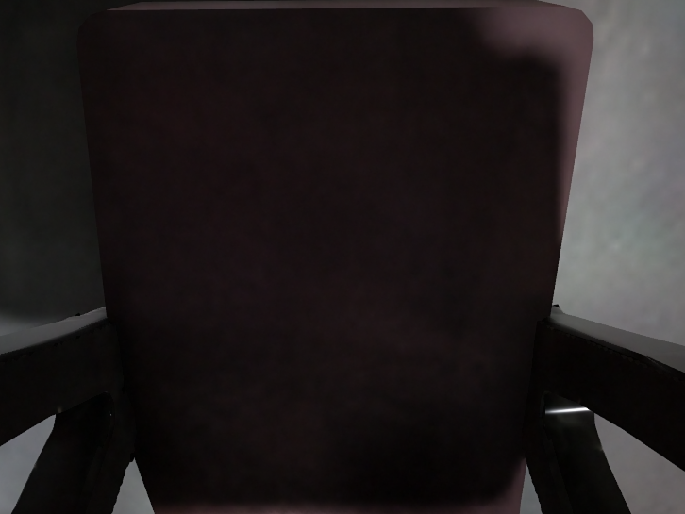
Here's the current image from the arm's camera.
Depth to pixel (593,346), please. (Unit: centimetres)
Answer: 7.0
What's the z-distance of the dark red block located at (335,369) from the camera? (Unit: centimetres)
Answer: 8.9
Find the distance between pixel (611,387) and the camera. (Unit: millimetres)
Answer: 66
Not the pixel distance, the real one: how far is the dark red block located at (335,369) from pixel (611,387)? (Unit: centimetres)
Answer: 3.6
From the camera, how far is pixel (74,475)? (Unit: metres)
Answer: 0.080
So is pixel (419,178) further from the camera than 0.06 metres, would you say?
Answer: yes
